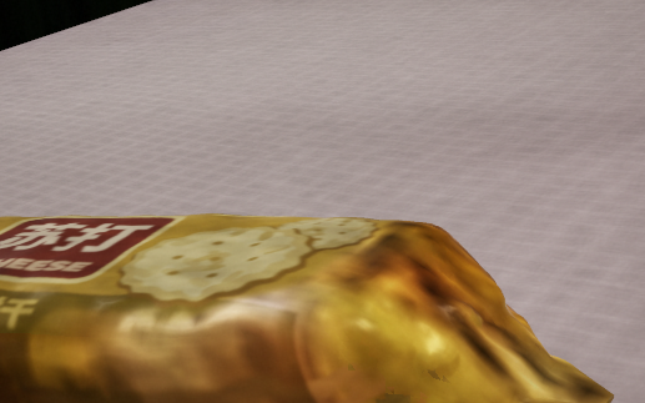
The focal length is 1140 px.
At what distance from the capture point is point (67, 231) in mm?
213

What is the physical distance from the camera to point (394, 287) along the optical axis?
177mm

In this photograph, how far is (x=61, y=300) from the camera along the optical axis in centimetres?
18.5

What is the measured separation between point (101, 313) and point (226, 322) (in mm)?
22

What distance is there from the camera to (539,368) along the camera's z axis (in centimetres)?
18.4

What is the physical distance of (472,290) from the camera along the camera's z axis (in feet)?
0.616

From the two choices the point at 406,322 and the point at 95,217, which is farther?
the point at 95,217

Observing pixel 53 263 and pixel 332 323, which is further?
pixel 53 263

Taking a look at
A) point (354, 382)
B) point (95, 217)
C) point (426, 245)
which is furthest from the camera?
point (95, 217)

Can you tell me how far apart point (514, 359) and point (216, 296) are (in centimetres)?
4.8

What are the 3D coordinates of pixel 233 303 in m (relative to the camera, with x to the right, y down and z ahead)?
(-0.013, 0.016, 0.173)

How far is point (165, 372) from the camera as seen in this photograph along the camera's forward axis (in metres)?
0.173

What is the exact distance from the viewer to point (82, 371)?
177 millimetres

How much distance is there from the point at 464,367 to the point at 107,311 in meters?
0.056

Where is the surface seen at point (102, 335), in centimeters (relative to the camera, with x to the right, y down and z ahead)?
(-3.4, 2.1, 17.6)

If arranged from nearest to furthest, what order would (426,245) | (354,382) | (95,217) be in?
(354,382)
(426,245)
(95,217)

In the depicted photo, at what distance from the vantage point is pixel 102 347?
175mm

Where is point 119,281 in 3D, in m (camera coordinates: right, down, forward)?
(-0.033, 0.013, 0.187)

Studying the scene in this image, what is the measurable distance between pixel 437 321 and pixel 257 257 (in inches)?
1.22

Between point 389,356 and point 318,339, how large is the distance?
1.1 centimetres

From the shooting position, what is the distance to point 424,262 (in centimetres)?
18.6
